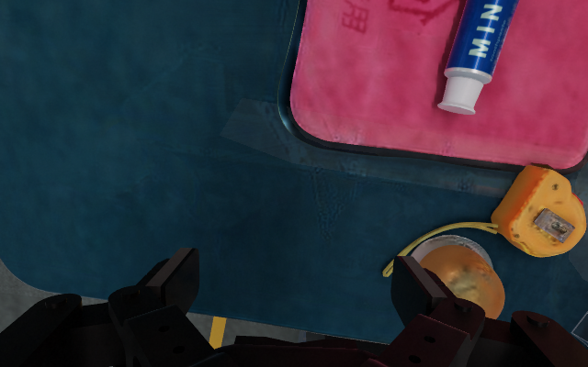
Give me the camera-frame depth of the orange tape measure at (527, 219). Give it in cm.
29.2

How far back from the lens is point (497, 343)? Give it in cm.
9.3

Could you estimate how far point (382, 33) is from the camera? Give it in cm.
29.2

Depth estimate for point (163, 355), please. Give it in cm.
6.8

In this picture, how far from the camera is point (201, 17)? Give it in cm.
29.6

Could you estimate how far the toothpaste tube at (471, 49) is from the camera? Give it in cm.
26.1

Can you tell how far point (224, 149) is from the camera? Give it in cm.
31.9

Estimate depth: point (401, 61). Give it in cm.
29.6

